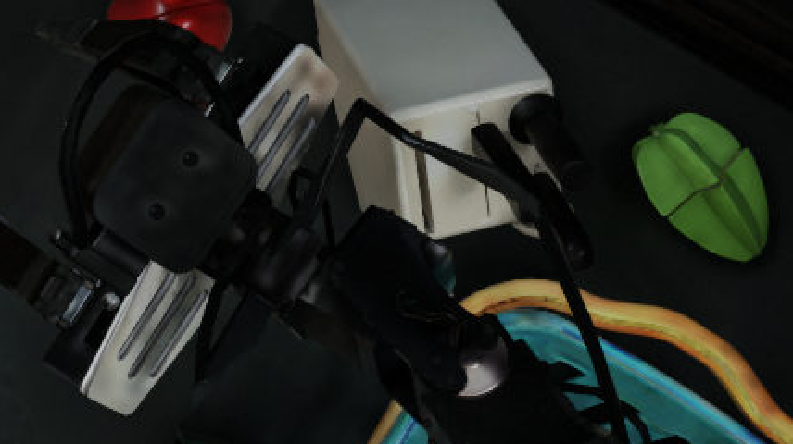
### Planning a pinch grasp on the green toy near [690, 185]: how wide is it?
5.2 cm

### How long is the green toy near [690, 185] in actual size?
7.6 cm

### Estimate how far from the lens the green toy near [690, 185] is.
91.7 cm

